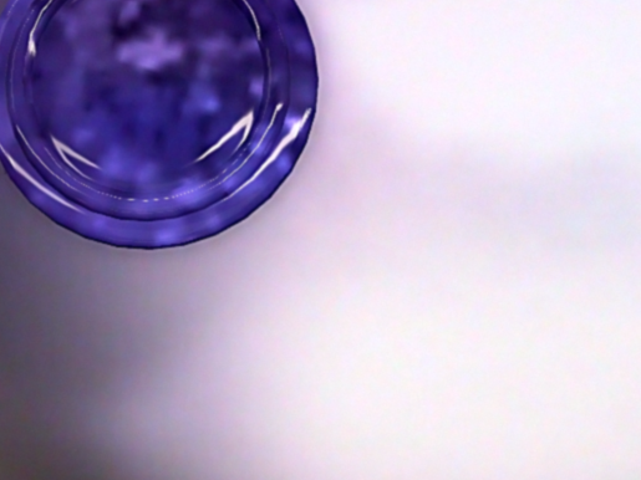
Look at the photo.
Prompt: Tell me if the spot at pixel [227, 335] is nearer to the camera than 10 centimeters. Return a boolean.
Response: True

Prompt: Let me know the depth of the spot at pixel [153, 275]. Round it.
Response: About 8 centimeters

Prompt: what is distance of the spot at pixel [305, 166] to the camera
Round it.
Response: About 9 centimeters

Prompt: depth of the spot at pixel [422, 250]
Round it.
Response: About 8 centimeters

